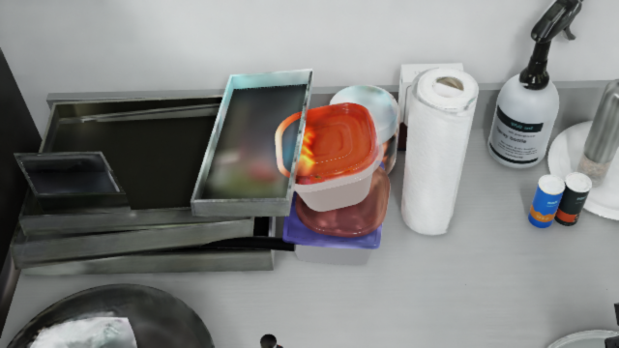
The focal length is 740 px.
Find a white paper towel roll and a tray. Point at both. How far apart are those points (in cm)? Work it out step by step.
White paper towel roll: pixel (449, 87), depth: about 105.8 cm
Tray: pixel (241, 172), depth: about 107.4 cm
Difference across the image: about 32.3 cm
Depth difference = 107.4 - 105.8 = 1.6 cm
Total distance = sqrt(difference across the image^2 + depth difference^2) = sqrt(32.3^2 + 1.6^2) = 32.3 cm
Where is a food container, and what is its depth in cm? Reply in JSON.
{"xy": [354, 187], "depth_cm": 106.9}
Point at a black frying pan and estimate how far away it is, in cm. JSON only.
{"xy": [159, 311], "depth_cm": 110.0}
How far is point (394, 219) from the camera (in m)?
1.228
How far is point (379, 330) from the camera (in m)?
1.096
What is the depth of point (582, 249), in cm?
117.7
